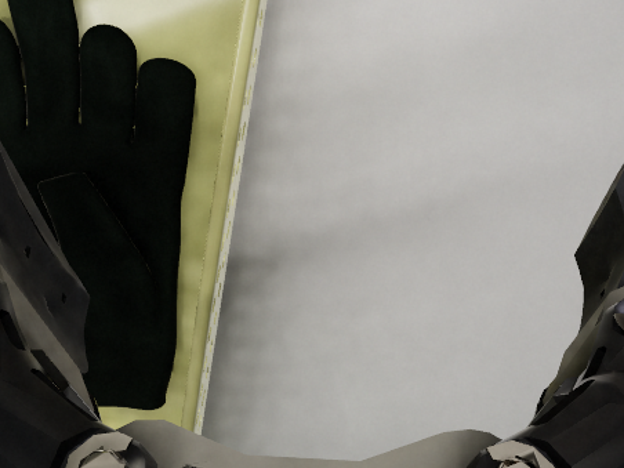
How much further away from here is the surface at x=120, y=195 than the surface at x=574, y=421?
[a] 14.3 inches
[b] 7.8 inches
[b] 7.8 inches

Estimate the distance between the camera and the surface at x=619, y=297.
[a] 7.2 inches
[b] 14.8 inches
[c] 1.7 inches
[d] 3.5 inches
[d] 3.5 inches

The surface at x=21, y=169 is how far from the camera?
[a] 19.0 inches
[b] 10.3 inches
[b] 10.3 inches

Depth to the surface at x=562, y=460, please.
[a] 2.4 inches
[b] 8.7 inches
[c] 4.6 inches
[a] 2.4 inches

